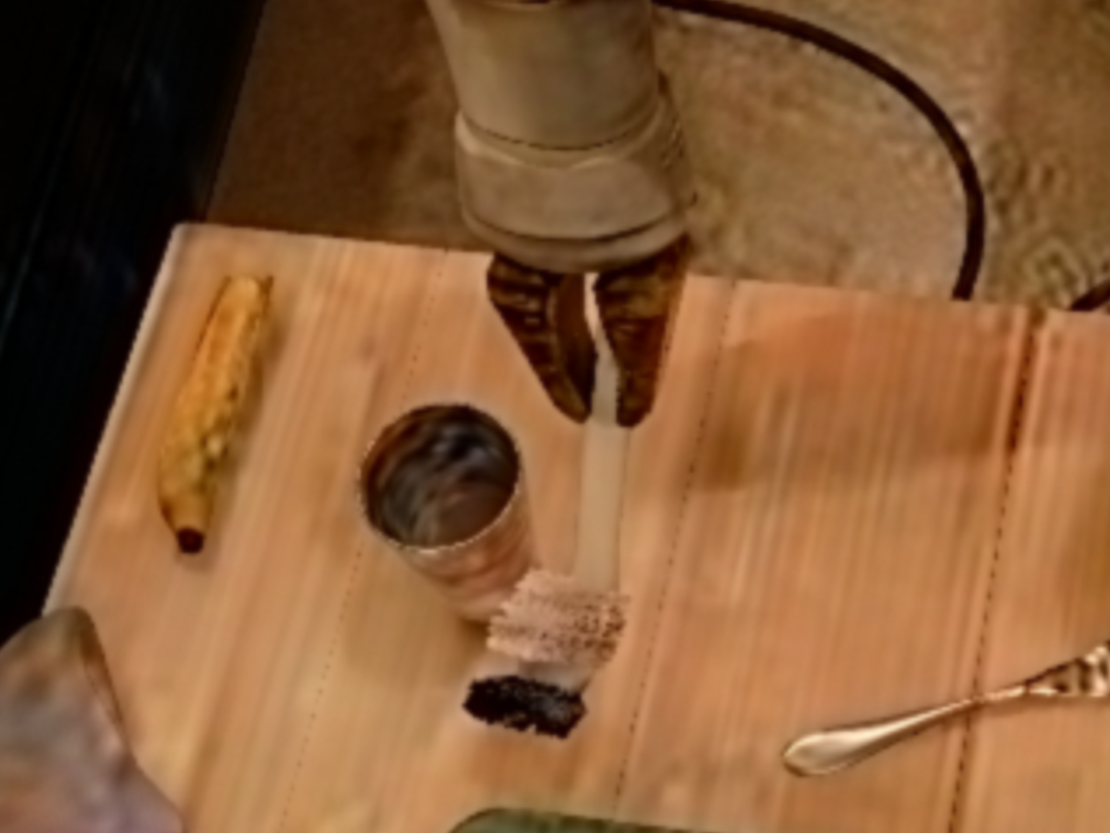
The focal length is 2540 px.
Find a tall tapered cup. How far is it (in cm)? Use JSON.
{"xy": [428, 456], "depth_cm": 114.4}
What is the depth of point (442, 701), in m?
1.168
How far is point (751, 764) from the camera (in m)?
1.137
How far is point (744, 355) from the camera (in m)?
1.234
